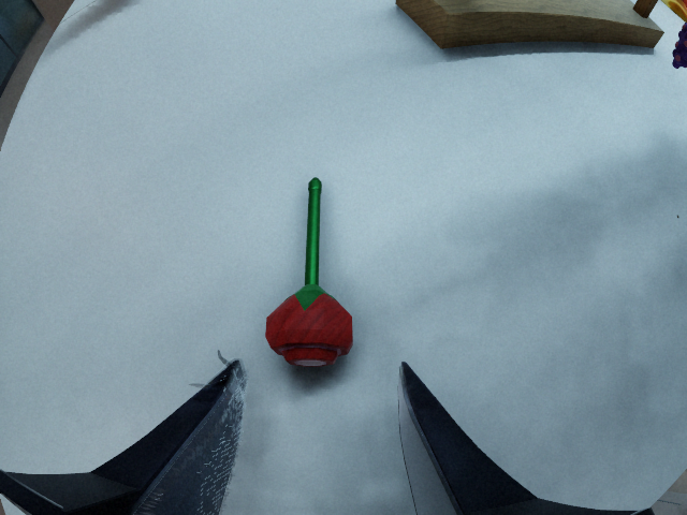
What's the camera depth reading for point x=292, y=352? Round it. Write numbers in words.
Ten centimetres
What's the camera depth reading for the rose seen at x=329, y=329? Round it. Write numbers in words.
Ten centimetres
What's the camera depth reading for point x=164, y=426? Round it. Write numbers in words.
Seven centimetres
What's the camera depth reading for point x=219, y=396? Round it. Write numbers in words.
Eight centimetres
